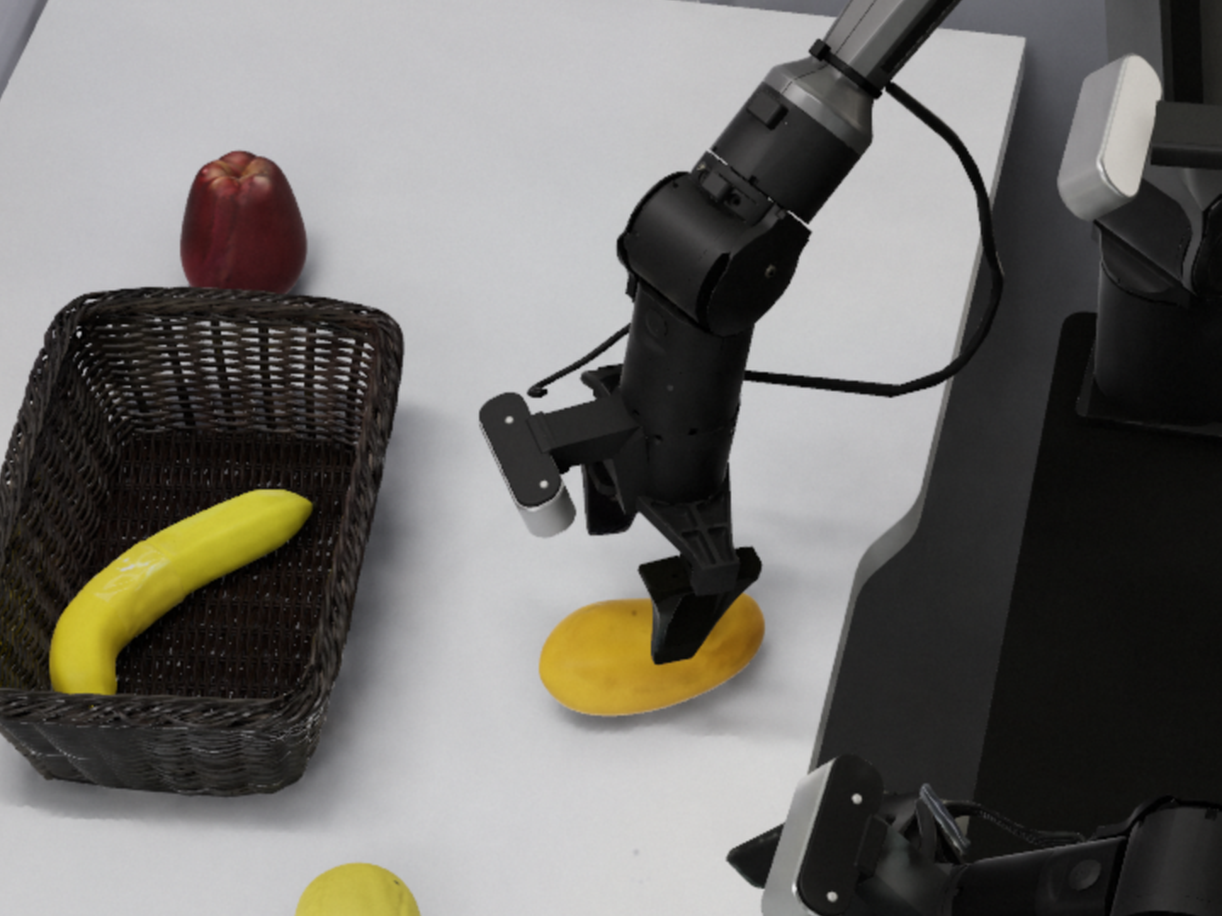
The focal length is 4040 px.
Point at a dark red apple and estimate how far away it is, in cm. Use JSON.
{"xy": [226, 206], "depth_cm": 221.4}
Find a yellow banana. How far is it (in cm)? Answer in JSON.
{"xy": [79, 638], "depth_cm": 203.5}
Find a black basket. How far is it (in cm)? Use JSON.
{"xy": [276, 741], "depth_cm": 197.2}
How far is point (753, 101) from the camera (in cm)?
182.5
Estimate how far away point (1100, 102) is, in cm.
165.5
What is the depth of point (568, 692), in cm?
201.3
